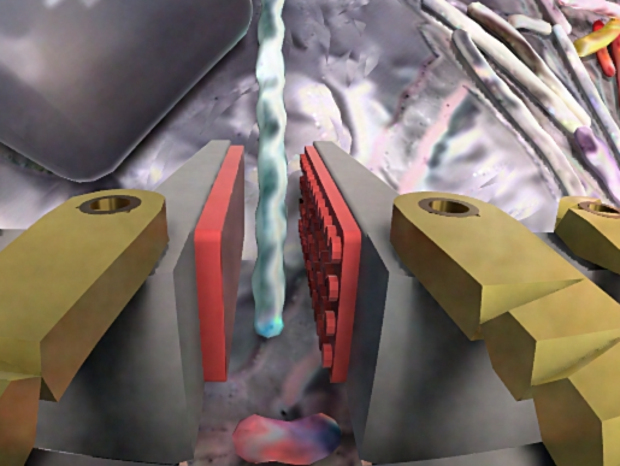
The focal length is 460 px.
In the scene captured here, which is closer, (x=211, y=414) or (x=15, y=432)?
(x=15, y=432)

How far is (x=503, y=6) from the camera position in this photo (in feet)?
0.486

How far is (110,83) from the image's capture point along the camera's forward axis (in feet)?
0.312

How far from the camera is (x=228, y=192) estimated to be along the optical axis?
65mm

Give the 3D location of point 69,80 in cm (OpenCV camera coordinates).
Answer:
(-5.3, -3.4, 9.0)

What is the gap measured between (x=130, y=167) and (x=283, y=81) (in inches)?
1.89

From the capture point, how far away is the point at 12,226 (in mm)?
110

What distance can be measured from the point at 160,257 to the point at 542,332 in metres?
0.032

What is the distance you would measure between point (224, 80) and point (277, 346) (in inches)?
2.99

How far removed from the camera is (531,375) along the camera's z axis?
0.071 feet

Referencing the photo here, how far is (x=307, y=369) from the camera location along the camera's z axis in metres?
0.110

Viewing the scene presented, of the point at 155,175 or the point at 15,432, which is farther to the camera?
the point at 155,175

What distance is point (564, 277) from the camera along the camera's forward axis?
0.094 feet

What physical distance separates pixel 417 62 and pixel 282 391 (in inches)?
4.10

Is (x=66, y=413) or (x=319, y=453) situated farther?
(x=319, y=453)

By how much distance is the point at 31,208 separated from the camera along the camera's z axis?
0.112 meters

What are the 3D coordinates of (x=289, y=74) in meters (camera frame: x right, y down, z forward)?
(-0.006, -0.047, 0.130)
